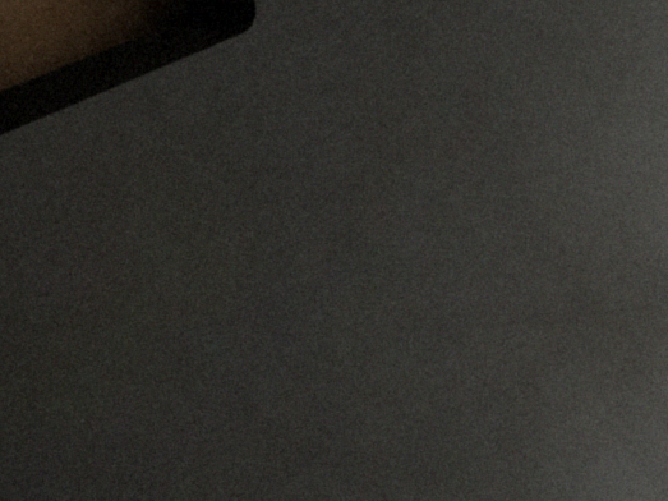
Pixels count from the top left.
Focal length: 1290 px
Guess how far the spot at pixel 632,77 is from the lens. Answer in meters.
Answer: 0.372 m, roughly.
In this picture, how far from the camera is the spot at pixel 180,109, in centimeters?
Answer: Estimated at 22.1 cm.
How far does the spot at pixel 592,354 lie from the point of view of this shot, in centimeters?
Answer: 39.2 cm or so.
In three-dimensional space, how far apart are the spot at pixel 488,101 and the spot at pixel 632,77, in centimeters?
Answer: Approximately 8.1 cm.
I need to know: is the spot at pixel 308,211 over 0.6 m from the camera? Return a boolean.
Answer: false
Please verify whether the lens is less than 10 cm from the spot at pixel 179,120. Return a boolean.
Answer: false
